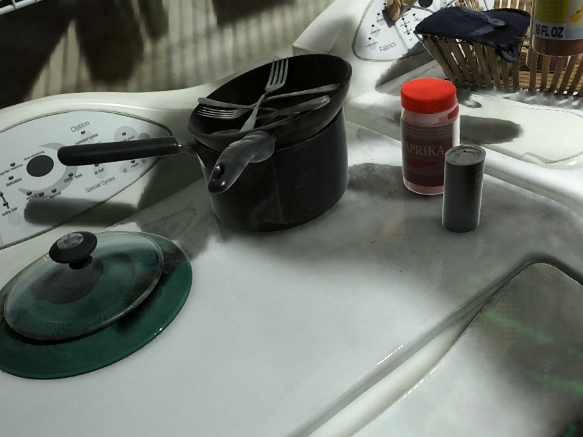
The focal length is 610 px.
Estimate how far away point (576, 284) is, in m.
0.63
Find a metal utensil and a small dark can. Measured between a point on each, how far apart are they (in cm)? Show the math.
Metal utensil: at (241, 112), depth ~ 75.2 cm
Small dark can: at (467, 191), depth ~ 64.3 cm
Difference across the image ~ 26.8 cm
Depth difference = 75.2 - 64.3 = 10.9 cm
Straight-line distance = sqrt(difference across the image**2 + depth difference**2) = sqrt(26.8**2 + 10.9**2) = 28.9 cm
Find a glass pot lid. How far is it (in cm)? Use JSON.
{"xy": [48, 294], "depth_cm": 65.2}
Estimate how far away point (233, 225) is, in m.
0.76
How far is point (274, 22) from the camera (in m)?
1.29
